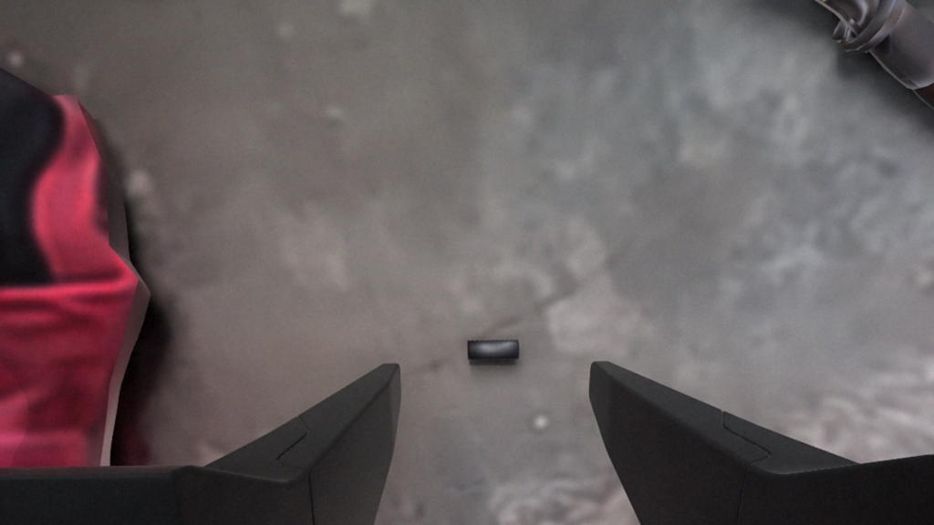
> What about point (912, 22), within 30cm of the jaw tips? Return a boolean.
True
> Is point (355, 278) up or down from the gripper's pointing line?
Move the gripper up.
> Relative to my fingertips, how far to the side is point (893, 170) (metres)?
Looks like 0.119m right.
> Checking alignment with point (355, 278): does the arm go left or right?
Pretty sure it's left.
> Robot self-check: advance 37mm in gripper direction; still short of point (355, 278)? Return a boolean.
False
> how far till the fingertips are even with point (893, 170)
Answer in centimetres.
2.6cm.
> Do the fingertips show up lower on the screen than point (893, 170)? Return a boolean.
True.
